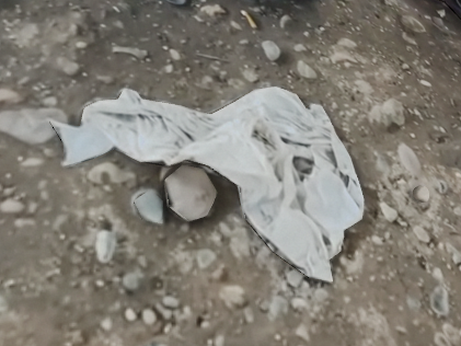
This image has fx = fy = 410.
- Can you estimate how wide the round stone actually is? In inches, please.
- 2.1 inches
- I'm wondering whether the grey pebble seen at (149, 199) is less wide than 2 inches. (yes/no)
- Yes
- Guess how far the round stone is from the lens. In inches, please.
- 16.8 inches
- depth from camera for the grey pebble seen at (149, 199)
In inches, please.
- 16.6 inches
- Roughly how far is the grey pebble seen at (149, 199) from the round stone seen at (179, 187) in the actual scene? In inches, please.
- 1.3 inches
